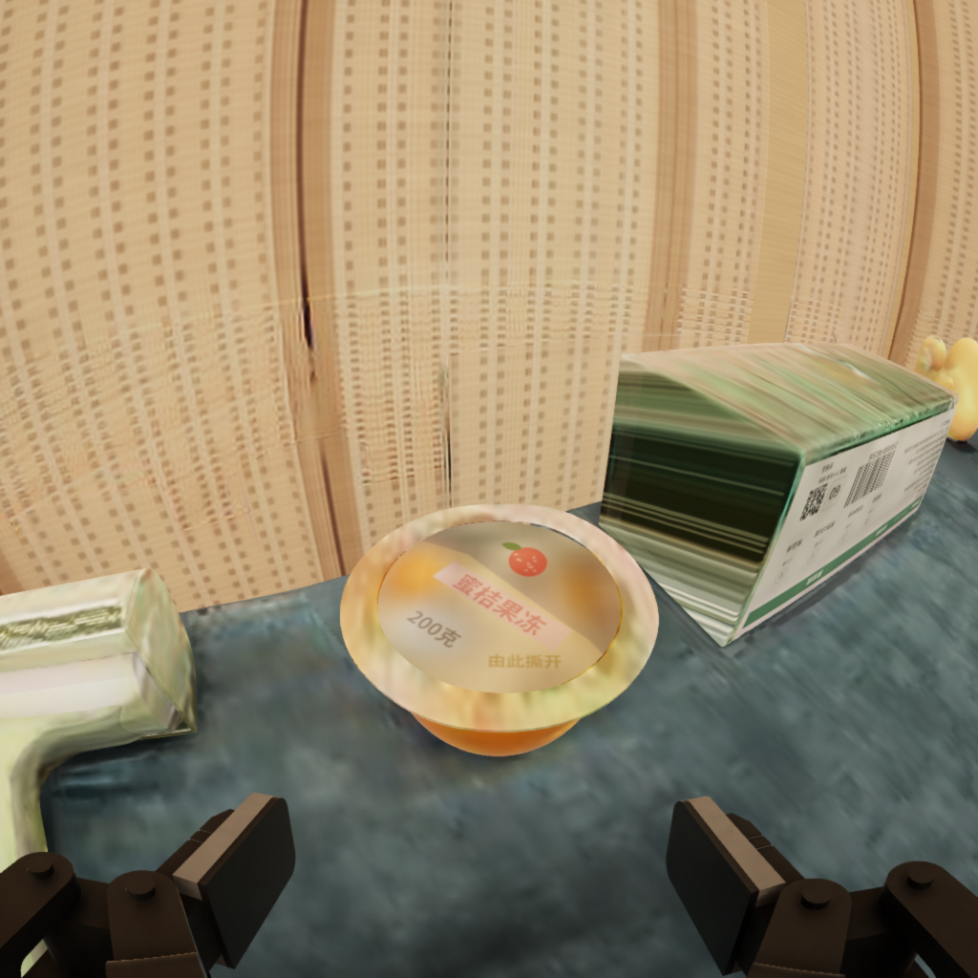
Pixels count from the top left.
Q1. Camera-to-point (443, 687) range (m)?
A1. 0.111 metres.

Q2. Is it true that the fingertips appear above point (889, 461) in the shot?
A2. No.

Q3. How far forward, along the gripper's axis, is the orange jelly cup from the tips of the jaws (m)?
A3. 0.027 metres.

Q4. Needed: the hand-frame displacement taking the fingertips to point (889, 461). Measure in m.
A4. Right 0.197 metres, then up 0.099 metres, then forward 0.083 metres.

